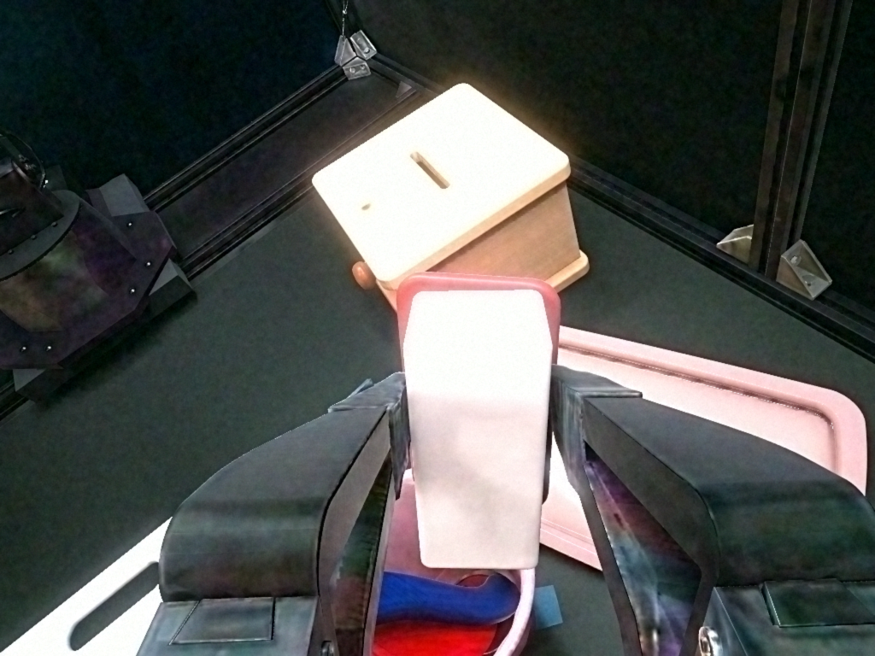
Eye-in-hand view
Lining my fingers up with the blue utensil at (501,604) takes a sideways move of 2.5 centimetres to the right.
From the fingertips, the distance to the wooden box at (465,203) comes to 25.8 centimetres.
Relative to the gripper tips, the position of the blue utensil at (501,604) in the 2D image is lower.
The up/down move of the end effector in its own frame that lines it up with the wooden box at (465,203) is 3.3 centimetres down.
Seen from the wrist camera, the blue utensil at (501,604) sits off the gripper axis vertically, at 20.2 centimetres down.
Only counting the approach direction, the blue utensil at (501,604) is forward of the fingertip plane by 8.2 centimetres.
